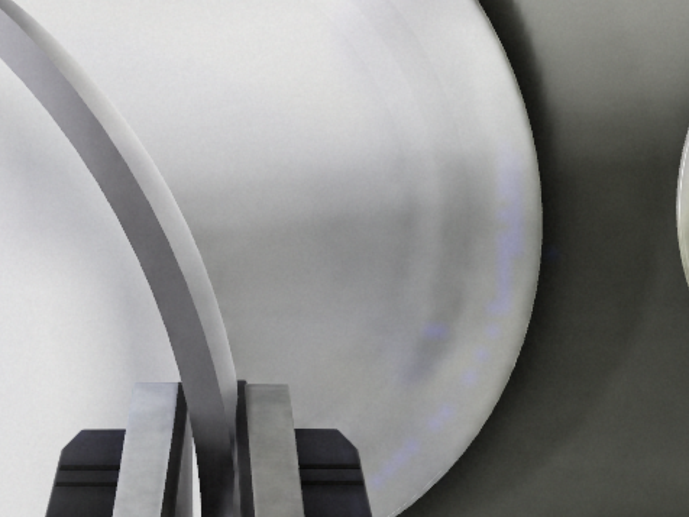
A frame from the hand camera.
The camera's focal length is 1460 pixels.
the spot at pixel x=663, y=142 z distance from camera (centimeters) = 28.3
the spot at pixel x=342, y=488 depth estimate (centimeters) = 14.3
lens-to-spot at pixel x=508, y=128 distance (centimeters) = 27.9
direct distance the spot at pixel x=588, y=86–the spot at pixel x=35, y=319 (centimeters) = 13.6
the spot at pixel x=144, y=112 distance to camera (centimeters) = 29.9
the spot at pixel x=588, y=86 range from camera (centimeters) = 28.3
